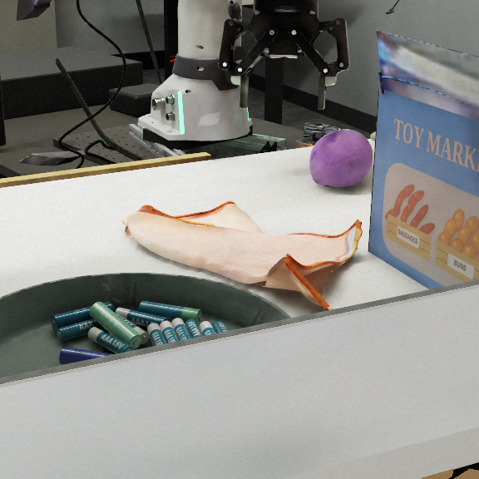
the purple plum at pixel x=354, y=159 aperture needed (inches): 3
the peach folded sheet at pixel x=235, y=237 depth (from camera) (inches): 35
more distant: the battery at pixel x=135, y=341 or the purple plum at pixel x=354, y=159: purple plum
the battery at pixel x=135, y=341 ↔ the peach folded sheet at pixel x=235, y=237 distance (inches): 9
